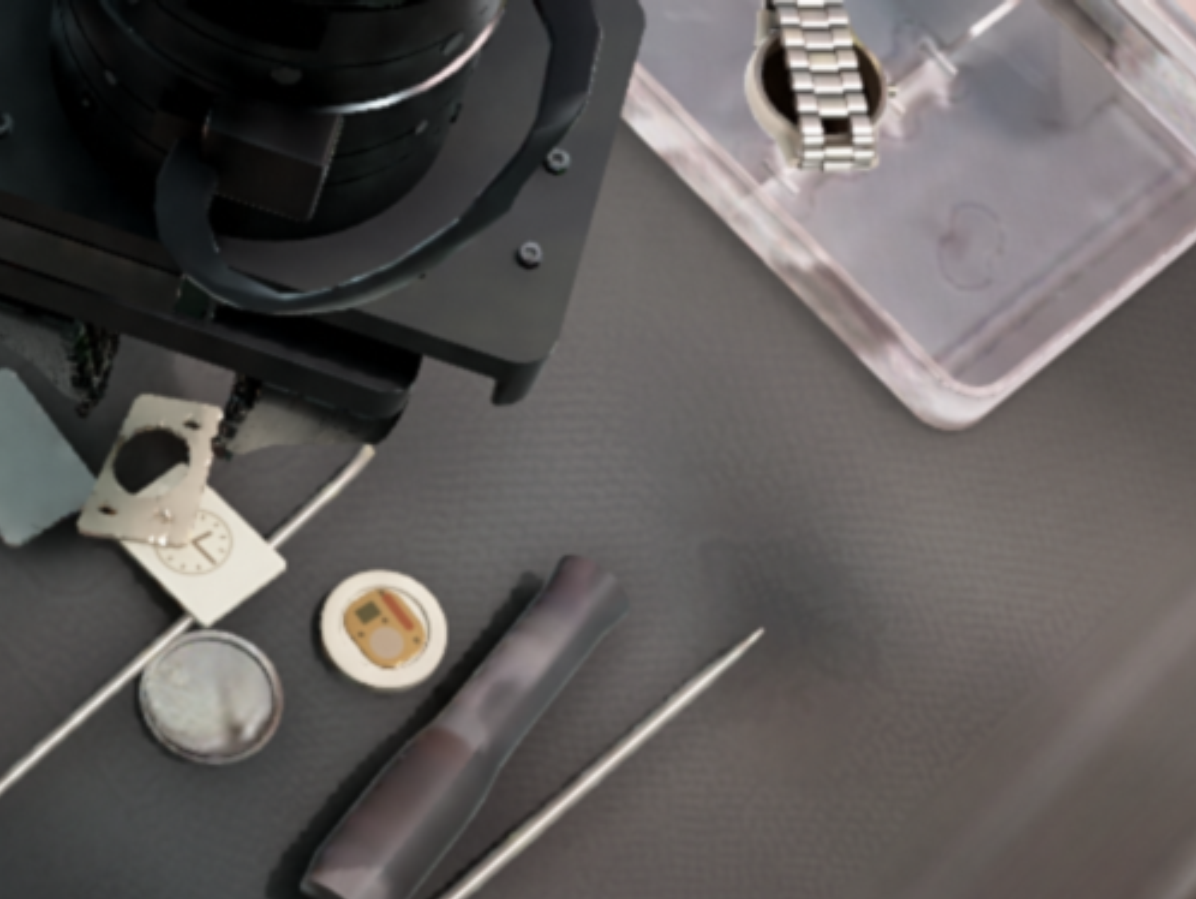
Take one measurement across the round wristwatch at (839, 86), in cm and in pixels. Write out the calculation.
True span: about 3.0 cm
Edge pixels: (744, 86), (895, 86)
Apparent span = 895 - 744 = 151 px
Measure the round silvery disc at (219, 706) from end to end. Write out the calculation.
True span: about 2.3 cm
Edge pixels: (163, 650), (260, 747)
Apparent span = sqrt((260 - 163)^2 + (747 - 650)^2) = 137 px
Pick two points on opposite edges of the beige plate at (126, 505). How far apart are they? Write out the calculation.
True span: about 1.8 cm
Edge pixels: (106, 459), (203, 485)
Apparent span = sqrt((203 - 106)^2 + (485 - 459)^2) = 100 px
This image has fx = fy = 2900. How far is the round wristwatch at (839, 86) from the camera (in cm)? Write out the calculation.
Distance = focal length * true span / apparent span = 2900 * 3.0 / 151 = 57.6 cm
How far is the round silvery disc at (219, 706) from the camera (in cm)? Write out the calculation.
Distance = focal length * true span / apparent span = 2900 * 2.3 / 137 = 48.7 cm
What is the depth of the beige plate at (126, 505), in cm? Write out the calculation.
Distance = focal length * true span / apparent span = 2900 * 1.8 / 100 = 52.2 cm
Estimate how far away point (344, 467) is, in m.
0.51
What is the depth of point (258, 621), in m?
0.50
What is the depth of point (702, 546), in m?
0.52
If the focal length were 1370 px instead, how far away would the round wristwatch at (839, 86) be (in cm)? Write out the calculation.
Distance = focal length * true span / apparent span = 1370 * 3.0 / 151 = 27.2 cm
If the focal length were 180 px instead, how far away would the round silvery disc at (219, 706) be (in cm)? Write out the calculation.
Distance = focal length * true span / apparent span = 180 * 2.3 / 137 = 3.0 cm
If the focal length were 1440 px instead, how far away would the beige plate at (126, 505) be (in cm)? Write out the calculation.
Distance = focal length * true span / apparent span = 1440 * 1.8 / 100 = 25.9 cm
